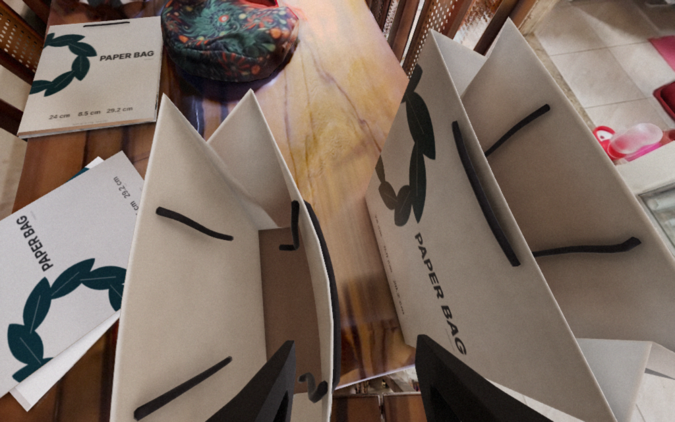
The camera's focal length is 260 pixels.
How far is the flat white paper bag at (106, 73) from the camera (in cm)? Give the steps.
Real span ≈ 24.4 cm
Edges: (32, 80), (159, 69)
Span in pixels = √((159 − 32)² + (80 − 69)²) = 127 px
Distance from the camera = focal length × real span ÷ span in pixels = 260 × 24.4 ÷ 127 = 50.0 cm
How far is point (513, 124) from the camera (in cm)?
20.9
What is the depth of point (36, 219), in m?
0.409
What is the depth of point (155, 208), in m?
0.144
